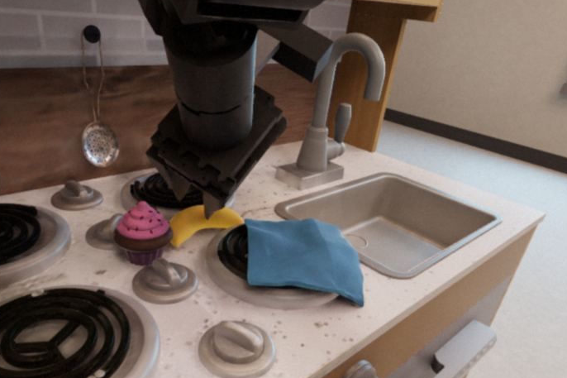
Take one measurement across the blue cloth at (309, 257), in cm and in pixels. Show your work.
Physical size ~ 10.2 cm
Edges: (247, 245), (360, 267)
Size in pixels = sqrt((360 - 247)**2 + (267 - 245)**2) = 115 px
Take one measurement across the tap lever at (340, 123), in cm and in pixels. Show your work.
Physical size ~ 5.5 cm
Edges: (337, 142), (345, 103)
Size in pixels = sqrt((345 - 337)**2 + (142 - 103)**2) = 40 px
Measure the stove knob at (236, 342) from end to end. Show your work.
Physical size ~ 3.5 cm
Edges: (212, 340), (262, 345)
Size in pixels = sqrt((262 - 212)**2 + (345 - 340)**2) = 50 px
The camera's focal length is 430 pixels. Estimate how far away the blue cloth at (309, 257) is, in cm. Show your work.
Distance = focal length * physical size / size in pixels = 430 * 10.2 / 115 = 38.1 cm
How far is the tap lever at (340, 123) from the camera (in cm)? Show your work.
Distance = focal length * physical size / size in pixels = 430 * 5.5 / 40 = 59.1 cm
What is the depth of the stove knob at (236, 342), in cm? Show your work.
Distance = focal length * physical size / size in pixels = 430 * 3.5 / 50 = 30.1 cm
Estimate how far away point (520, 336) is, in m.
1.300
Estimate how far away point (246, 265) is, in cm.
36.3
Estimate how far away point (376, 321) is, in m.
0.345
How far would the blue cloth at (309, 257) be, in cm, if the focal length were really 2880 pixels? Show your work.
Distance = focal length * physical size / size in pixels = 2880 * 10.2 / 115 = 255.4 cm
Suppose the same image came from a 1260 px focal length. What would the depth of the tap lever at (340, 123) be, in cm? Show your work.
Distance = focal length * physical size / size in pixels = 1260 * 5.5 / 40 = 173.2 cm
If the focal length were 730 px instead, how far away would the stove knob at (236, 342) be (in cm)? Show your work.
Distance = focal length * physical size / size in pixels = 730 * 3.5 / 50 = 51.1 cm
